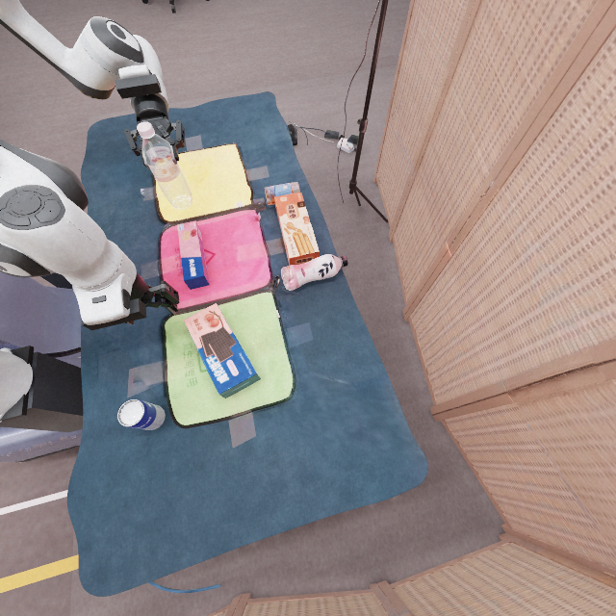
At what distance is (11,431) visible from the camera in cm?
101.4

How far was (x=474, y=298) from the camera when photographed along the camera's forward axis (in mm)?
973

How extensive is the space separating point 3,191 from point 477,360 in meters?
1.169

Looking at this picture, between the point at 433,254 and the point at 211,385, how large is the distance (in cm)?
95.3

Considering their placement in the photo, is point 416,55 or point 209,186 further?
point 416,55

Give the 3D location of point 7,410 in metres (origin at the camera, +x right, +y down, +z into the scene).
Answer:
(-0.687, 0.234, 0.709)

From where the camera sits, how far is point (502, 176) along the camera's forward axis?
781 mm

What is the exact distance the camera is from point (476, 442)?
114.0 cm

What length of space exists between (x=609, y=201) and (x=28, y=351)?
1.276 m

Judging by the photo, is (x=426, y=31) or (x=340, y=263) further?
(x=426, y=31)

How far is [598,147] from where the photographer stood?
55.0 centimetres

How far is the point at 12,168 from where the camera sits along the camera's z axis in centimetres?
43.7

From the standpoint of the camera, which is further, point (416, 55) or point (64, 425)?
point (416, 55)

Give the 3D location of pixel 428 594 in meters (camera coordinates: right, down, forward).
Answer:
(0.378, 0.896, 0.971)

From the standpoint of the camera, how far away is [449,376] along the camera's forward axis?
1.197m

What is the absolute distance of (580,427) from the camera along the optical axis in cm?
69.6

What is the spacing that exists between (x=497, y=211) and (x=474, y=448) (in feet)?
2.864
